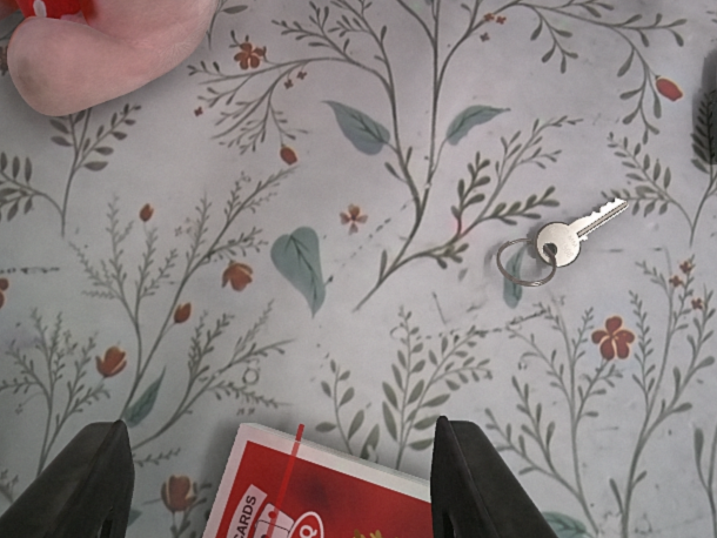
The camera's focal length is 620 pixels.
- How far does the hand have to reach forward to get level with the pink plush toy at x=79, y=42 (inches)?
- roughly 6 inches
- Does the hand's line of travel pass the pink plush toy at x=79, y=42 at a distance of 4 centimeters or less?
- no
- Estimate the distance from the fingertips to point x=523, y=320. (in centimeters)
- roughly 14 centimeters
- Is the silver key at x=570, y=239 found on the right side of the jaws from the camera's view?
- yes
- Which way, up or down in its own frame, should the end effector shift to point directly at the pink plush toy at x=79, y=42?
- up
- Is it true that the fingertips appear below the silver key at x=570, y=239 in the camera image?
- yes
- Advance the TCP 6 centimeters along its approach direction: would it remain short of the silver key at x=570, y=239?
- yes
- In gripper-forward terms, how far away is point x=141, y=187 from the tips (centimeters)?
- roughly 16 centimeters
